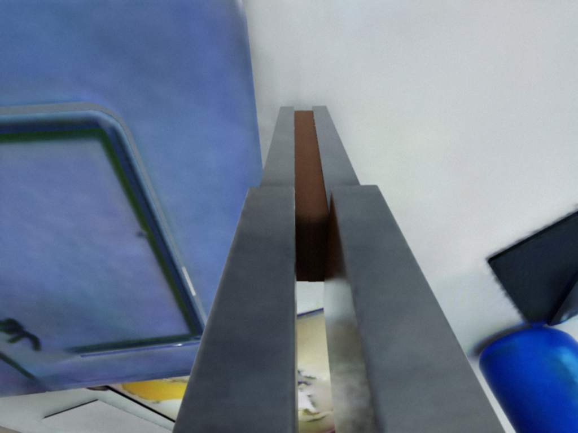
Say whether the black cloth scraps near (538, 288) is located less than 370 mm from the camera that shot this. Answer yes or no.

yes

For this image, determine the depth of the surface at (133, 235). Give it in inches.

4.3 in

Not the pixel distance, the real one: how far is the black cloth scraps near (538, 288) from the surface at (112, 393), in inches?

10.7 in

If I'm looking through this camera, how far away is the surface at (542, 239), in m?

0.134 m

